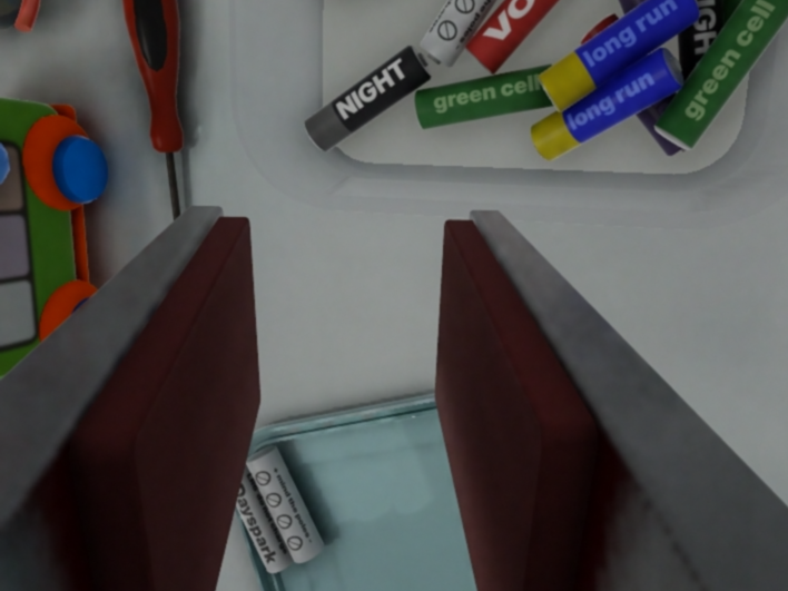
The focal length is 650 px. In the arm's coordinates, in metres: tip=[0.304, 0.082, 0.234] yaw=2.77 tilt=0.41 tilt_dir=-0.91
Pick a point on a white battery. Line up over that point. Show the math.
White battery: at (297, 523)
Spot straight below the gripper: (516, 217)
Gap right in the image ≈ -0.083 m
Gap up in the image ≈ -0.130 m
Image right, in the arm's axes = (cos(yaw), sin(yaw)) = (cos(2.77), sin(2.77)) = (-0.932, 0.363)
Image up, in the arm's axes = (-sin(yaw), cos(yaw)) = (-0.363, -0.932)
Move = gap right × image right + gap up × image up = -0.083 × (-0.932, 0.363) + (-0.130) × (-0.363, -0.932) = (0.125, 0.091) m
New position = tip + move = (0.304, 0.082) + (0.125, 0.091) = (0.429, 0.173) m
Length of the move = √(0.125² + 0.091²) = 0.155 m
Lined up already (within 0.02 m)? 0.155 ≥ 0.02, so no
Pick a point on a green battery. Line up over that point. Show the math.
Green battery: at (729, 42)
Spot straight below the gripper: (516, 217)
Gap right in the image ≈ 0.062 m
Gap up in the image ≈ 0.055 m
Image right, in the arm's axes = (cos(yaw), sin(yaw)) = (cos(2.77), sin(2.77)) = (-0.932, 0.363)
Image up, in the arm's axes = (-sin(yaw), cos(yaw)) = (-0.363, -0.932)
Move = gap right × image right + gap up × image up = 0.062 × (-0.932, 0.363) + 0.055 × (-0.363, -0.932) = (-0.078, -0.029) m
New position = tip + move = (0.304, 0.082) + (-0.078, -0.029) = (0.226, 0.053) m
Length of the move = √((-0.078)² + (-0.029)²) = 0.083 m
Lined up already (within 0.02 m)? 0.083 ≥ 0.02, so no
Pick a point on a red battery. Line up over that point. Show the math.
Red battery: at (535, 5)
Spot straight below the gripper: (516, 217)
Gap right in the image ≈ 0.005 m
Gap up in the image ≈ 0.071 m
Image right, in the arm's axes = (cos(yaw), sin(yaw)) = (cos(2.77), sin(2.77)) = (-0.932, 0.363)
Image up, in the arm's axes = (-sin(yaw), cos(yaw)) = (-0.363, -0.932)
Move = gap right × image right + gap up × image up = 0.005 × (-0.932, 0.363) + 0.071 × (-0.363, -0.932) = (-0.030, -0.064) m
New position = tip + move = (0.304, 0.082) + (-0.030, -0.064) = (0.274, 0.018) m
Length of the move = √((-0.030)² + (-0.064)²) = 0.071 m
Lined up already (within 0.02 m)? 0.071 ≥ 0.02, so no
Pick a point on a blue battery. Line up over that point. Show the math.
Blue battery: at (600, 60)
Spot straight below the gripper: (516, 217)
Gap right in the image ≈ 0.026 m
Gap up in the image ≈ 0.051 m
Image right, in the arm's axes = (cos(yaw), sin(yaw)) = (cos(2.77), sin(2.77)) = (-0.932, 0.363)
Image up, in the arm's axes = (-sin(yaw), cos(yaw)) = (-0.363, -0.932)
Move = gap right × image right + gap up × image up = 0.026 × (-0.932, 0.363) + 0.051 × (-0.363, -0.932) = (-0.043, -0.038) m
New position = tip + move = (0.304, 0.082) + (-0.043, -0.038) = (0.261, 0.044) m
Length of the move = √((-0.043)² + (-0.038)²) = 0.057 m
Lined up already (within 0.02 m)? 0.057 ≥ 0.02, so no
